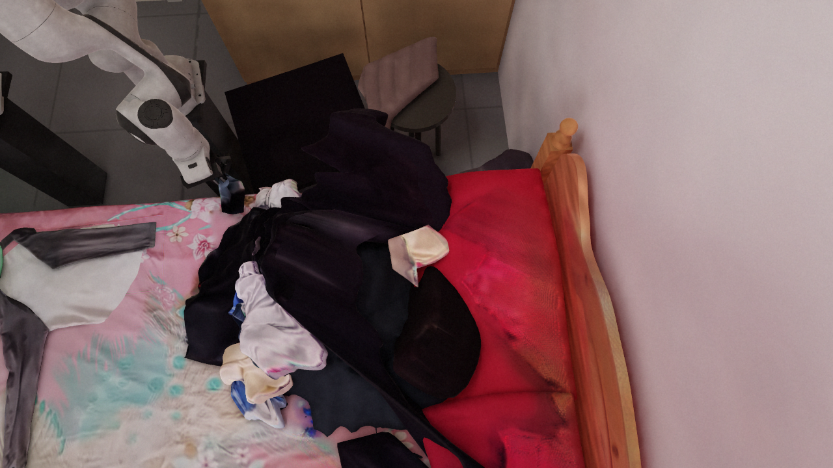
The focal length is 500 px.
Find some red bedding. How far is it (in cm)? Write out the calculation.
Pixel: (490, 208)
Edge pixels: (476, 171), (504, 392)
Size in pixels = sqrt((504 - 476)^2 + (392 - 171)^2) = 223 px
Actual size ≈ 56.0 cm
Distance = focal length * actual size / size in pixels = 500 * 56.0 / 223 = 125.6 cm
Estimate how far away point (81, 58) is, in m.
2.273
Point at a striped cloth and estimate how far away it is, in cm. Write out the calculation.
Pixel: (382, 89)
Edge pixels: (383, 56), (421, 92)
Size in pixels = sqrt((421 - 383)^2 + (92 - 56)^2) = 52 px
Actual size ≈ 17.8 cm
Distance = focal length * actual size / size in pixels = 500 * 17.8 / 52 = 171.2 cm
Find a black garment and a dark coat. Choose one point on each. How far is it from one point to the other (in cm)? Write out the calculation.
Black garment: pixel (451, 347), depth ≈ 111.4 cm
Dark coat: pixel (373, 169), depth ≈ 127.2 cm
Difference in the image plane ≈ 45.6 cm
Depth difference = 127.2 - 111.4 = 15.8 cm
Straight-line distance = sqrt(difference in the image plane^2 + depth difference^2) = sqrt(45.6^2 + 15.8^2) = 48.3 cm
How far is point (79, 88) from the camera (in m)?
2.222
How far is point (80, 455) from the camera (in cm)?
123.3
